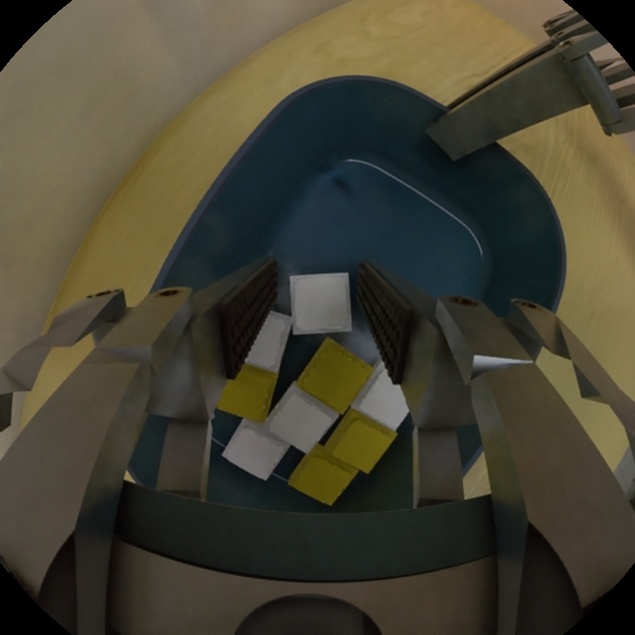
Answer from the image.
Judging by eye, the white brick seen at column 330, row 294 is 0.14 m from the camera.
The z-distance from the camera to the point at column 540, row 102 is 0.06 m.
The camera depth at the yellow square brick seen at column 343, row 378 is 0.14 m.
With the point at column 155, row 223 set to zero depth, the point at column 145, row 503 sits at -0.14 m.
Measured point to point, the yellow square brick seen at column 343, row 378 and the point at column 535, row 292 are 0.11 m apart.
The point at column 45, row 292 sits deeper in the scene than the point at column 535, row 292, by 0.03 m.
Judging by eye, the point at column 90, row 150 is 0.11 m from the camera.
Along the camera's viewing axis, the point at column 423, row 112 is 0.10 m out.
